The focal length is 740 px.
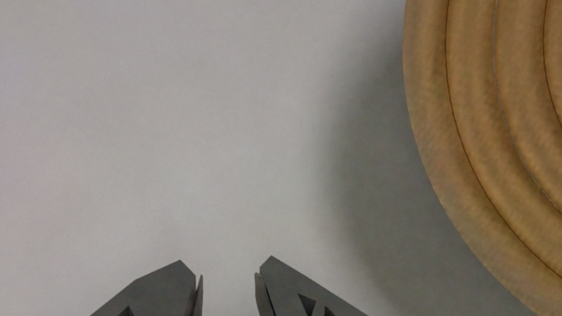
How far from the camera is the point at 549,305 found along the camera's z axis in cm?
12.7

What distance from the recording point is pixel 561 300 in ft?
0.414

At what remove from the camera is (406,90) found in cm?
13.0

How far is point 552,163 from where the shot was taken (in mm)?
125

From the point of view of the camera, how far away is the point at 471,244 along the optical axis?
0.424 ft

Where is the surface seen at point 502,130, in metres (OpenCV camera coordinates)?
(0.036, -0.004, 0.126)

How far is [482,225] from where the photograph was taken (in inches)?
5.06

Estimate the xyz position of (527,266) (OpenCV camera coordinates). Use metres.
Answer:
(0.041, 0.018, 0.127)

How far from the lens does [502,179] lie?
0.127m

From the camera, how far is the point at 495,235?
0.420ft

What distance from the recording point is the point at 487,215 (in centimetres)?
12.8

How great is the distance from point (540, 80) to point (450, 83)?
0.55 inches

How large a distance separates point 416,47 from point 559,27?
0.022 metres

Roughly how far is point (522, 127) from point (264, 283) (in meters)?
0.050

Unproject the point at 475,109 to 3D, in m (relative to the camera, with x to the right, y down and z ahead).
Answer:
(0.032, -0.008, 0.127)

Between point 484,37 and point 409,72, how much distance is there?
0.52 inches
